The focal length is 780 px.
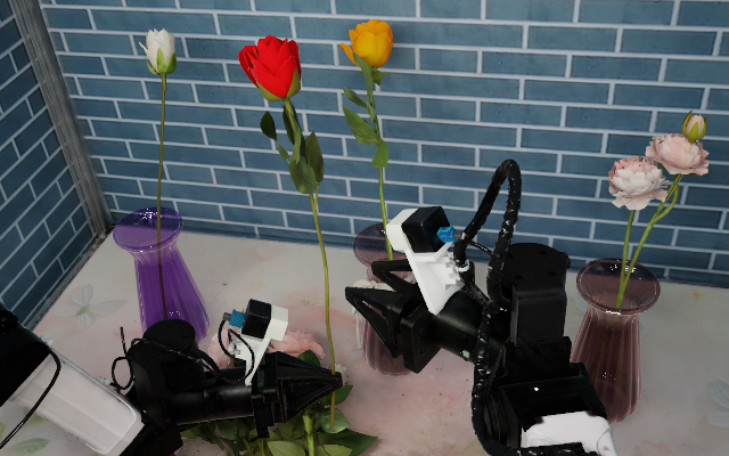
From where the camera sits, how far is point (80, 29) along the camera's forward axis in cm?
126.9

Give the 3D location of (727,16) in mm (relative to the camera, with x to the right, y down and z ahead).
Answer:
(470, -274, 1013)

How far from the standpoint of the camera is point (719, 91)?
1076 mm

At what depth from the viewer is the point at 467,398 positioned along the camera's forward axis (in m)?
1.094

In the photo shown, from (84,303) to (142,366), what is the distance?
1.768 ft

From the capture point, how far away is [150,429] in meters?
0.839

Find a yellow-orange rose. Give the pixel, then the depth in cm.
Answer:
(376, 32), 103.8 cm

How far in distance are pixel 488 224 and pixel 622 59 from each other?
0.353 meters

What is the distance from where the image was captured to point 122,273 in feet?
4.485

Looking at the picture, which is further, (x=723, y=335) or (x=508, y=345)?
(x=723, y=335)

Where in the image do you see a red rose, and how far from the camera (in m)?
(284, 67), 0.715 m

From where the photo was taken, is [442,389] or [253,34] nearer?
[442,389]

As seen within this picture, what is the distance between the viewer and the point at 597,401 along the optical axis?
1.936 feet

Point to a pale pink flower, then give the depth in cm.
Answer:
(685, 153), 87.3 cm

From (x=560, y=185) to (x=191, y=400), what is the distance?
663 millimetres

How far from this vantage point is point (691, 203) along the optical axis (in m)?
1.193

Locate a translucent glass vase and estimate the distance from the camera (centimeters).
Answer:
(604, 340), 96.4 centimeters

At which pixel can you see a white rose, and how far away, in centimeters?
(163, 58), 104.5 centimeters

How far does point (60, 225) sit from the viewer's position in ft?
4.644

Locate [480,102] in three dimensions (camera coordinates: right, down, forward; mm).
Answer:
(173, -189, 1171)

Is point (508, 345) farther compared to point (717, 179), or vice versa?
point (717, 179)

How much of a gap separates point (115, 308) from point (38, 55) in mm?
441
